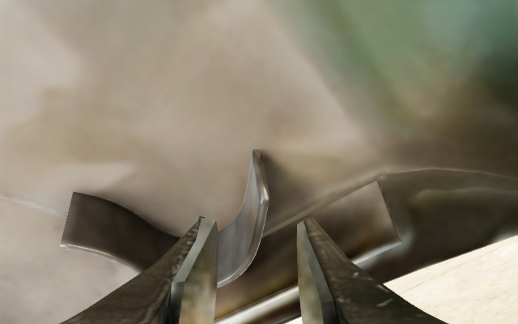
For the fingers to line up with the dark curved metal bracket seen at 144,240, the hand should shift 4 centimetres left.
Distance from the fingertips to the spot at pixel 268,253: 3 centimetres.
Distance from the claw tips to the spot at pixel 254,159 is estimated at 2 centimetres.
To grasp the spot at pixel 106,206, the jaws have to slide left.
The dark curved metal bracket seen at 144,240 appears at a camera distance of 16 centimetres.
